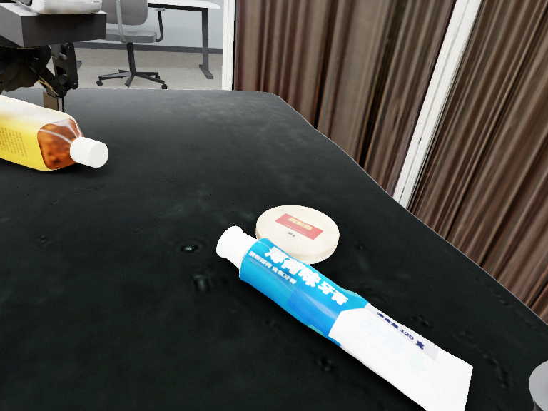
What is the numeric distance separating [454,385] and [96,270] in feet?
0.869

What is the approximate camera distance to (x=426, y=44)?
759 mm

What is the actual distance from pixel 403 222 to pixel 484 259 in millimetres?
450

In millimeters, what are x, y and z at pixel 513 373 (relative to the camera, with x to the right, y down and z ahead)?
(159, 111, 227)

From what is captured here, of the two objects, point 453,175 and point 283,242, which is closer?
point 283,242

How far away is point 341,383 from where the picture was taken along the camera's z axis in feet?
0.695

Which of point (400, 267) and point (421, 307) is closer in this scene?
point (421, 307)

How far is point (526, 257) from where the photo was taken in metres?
0.612

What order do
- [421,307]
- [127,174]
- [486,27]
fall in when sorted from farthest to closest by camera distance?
[486,27] > [127,174] > [421,307]

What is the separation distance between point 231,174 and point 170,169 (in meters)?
0.076

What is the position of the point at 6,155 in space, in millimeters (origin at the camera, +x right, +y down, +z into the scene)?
(-304, -56, 400)

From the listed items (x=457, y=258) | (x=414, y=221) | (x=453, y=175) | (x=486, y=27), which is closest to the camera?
(x=457, y=258)

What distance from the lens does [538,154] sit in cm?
58.4

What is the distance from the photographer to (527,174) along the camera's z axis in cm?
60.4

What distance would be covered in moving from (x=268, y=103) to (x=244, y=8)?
22.1 cm

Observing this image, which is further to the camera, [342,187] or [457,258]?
[342,187]

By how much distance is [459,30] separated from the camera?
0.723 meters

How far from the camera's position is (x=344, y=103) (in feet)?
2.749

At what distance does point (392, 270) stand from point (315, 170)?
198 mm

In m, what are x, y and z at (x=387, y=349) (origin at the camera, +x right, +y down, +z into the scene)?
(0.071, 0.090, 0.214)

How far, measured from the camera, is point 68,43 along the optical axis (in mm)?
406

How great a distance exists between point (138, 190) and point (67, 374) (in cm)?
21.4

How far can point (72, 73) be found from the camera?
1.411 ft
